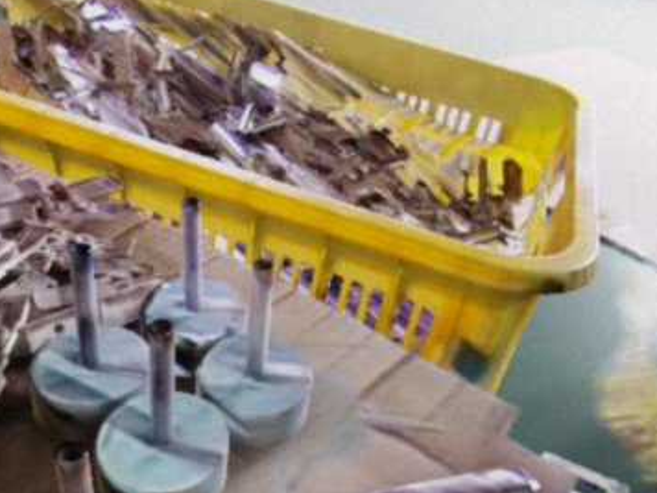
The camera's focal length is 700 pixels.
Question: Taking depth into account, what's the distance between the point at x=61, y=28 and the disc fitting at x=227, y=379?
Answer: The disc fitting at x=227, y=379 lies at a distance from the point at x=61, y=28 of about 0.865 metres.

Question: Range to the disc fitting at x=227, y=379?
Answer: From the viewpoint of this photo, the disc fitting at x=227, y=379 is 0.355 metres away.

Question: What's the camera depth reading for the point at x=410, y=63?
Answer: The range from the camera to the point at x=410, y=63 is 1.034 metres.

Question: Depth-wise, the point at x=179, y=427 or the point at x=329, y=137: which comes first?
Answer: Comparing the point at x=179, y=427 and the point at x=329, y=137, the smaller distance from the camera belongs to the point at x=179, y=427.

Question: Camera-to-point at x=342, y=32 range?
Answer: The point at x=342, y=32 has a depth from the camera of 1.048 metres.

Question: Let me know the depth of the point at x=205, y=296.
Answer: The point at x=205, y=296 appears at a camera distance of 0.407 metres.

